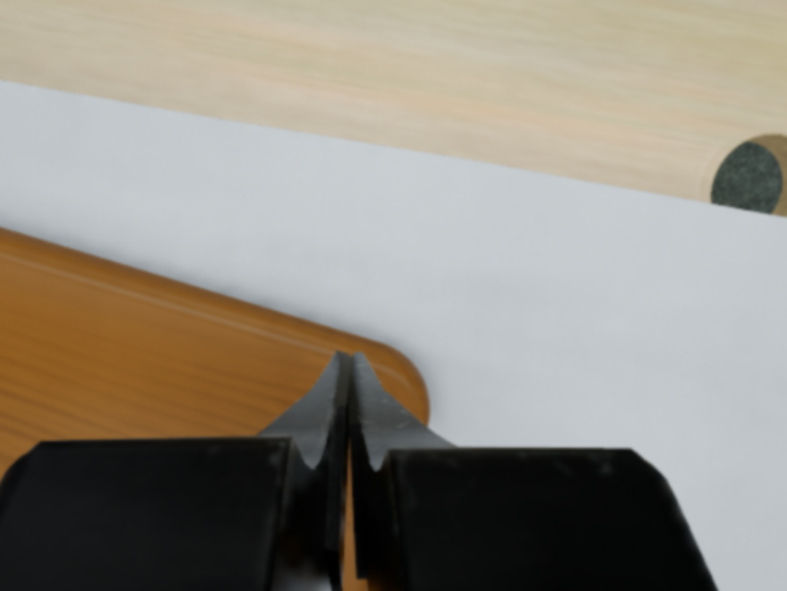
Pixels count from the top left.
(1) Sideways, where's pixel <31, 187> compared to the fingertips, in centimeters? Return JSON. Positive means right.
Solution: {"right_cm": -13.9}
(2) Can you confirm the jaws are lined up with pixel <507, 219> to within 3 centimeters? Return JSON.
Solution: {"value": false}
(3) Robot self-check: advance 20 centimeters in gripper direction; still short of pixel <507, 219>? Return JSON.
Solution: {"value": false}
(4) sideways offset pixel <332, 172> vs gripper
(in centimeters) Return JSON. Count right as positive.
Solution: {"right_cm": -0.7}
